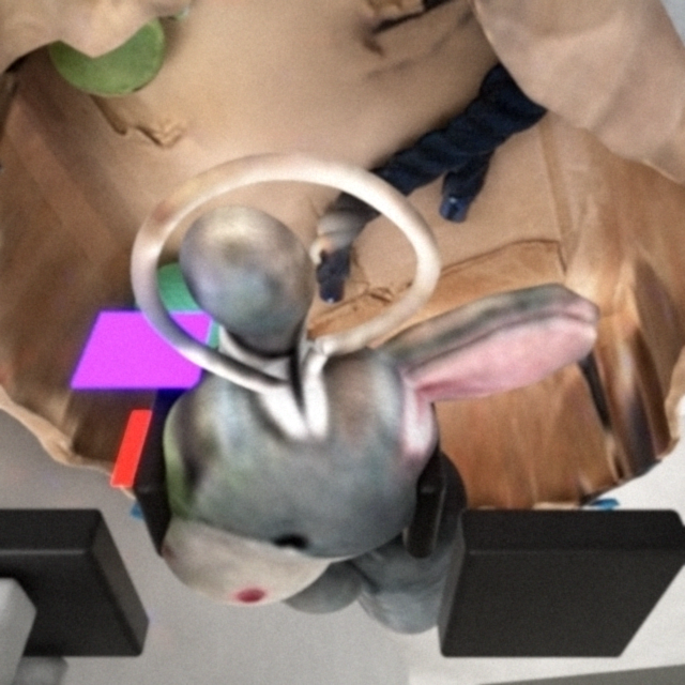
Between the gray plush animal at (306,439) and the dark blue rope toy at (482,138), the object deeper in the scene is the dark blue rope toy.
From the lens, the spot at (195,227) is about 8 cm away.
The distance from the dark blue rope toy at (482,138) to the gray plush animal at (306,439) is 19 cm.
Comparing the spot at (386,298) with the spot at (425,638), the object at greater depth is the spot at (425,638).
Between the spot at (557,14) and the spot at (559,499), the nearer to the camera turns out to be the spot at (557,14).
Measured from the camera, the spot at (420,379) is 9 cm away.
